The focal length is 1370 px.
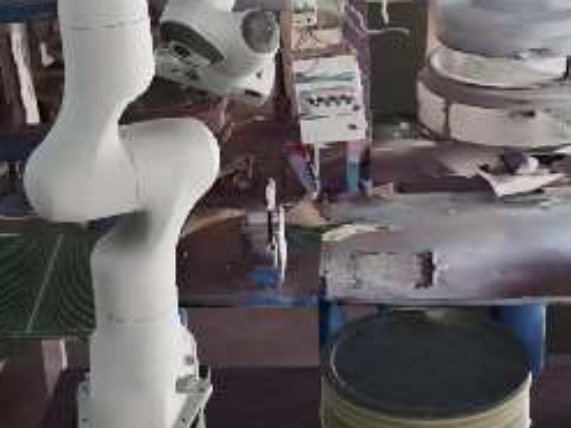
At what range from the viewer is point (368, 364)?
6.315 ft

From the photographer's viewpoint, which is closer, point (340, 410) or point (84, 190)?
point (84, 190)

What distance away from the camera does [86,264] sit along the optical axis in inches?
92.31

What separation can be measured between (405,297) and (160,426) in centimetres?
58.1

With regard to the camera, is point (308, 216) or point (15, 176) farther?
point (15, 176)

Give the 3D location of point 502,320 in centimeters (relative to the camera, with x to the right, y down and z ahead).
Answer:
(42.1, 20.6, 267.2)

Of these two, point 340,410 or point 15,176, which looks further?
point 15,176

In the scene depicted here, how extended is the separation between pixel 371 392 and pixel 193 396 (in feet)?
0.794

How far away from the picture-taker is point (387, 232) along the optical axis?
8.012ft

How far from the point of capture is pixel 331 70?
2.411 meters

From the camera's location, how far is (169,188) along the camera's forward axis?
1743mm

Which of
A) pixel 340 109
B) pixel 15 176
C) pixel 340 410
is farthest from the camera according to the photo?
pixel 15 176

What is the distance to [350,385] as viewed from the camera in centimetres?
187.5

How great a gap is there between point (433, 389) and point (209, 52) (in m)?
0.621

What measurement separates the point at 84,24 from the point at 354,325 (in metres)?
0.636

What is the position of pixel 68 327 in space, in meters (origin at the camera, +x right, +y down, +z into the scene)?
(-0.341, 0.178, 2.142)

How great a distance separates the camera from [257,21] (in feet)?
6.801

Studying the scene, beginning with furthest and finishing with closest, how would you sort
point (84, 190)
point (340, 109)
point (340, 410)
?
point (340, 109), point (340, 410), point (84, 190)

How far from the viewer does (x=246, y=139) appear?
257.5 centimetres

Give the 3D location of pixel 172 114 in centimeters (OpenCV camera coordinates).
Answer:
(-20.2, -17.7, 244.5)

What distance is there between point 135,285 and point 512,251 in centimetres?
82.1

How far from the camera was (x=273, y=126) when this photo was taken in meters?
2.575

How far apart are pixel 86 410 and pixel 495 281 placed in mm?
753
